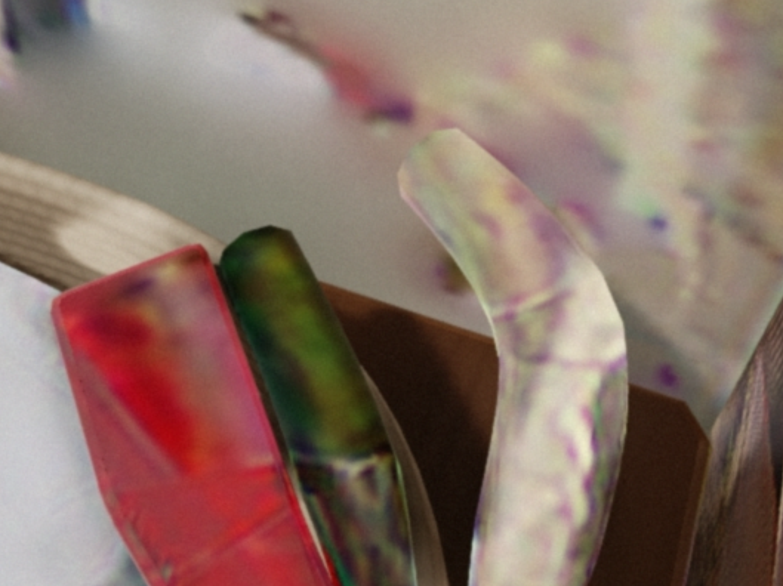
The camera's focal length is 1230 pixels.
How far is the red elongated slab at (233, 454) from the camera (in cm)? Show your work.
Physical size ≈ 6.3 cm
Edge pixels: (99, 492), (381, 414)
Size in the image = √((381 - 99)² + (492 - 414)²) = 293 px
Distance = focal length × physical size / size in the image = 1230 × 6.3 / 293 = 26.4 cm
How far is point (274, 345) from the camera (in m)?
0.284
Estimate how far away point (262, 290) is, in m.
0.294
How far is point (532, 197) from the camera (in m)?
0.296
